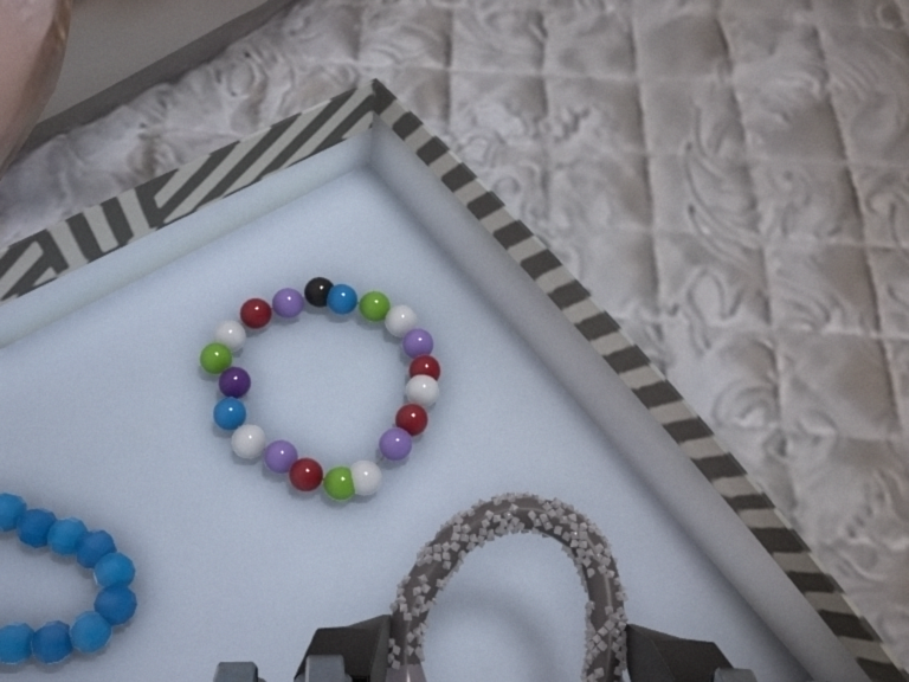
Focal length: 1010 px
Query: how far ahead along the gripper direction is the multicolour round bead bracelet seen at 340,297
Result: roughly 0.078 m
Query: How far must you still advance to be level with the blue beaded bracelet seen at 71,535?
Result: roughly 0.036 m
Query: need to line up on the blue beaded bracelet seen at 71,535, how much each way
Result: 0.113 m to the left / 0.013 m up
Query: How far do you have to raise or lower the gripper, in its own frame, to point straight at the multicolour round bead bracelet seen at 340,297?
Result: 0.077 m up
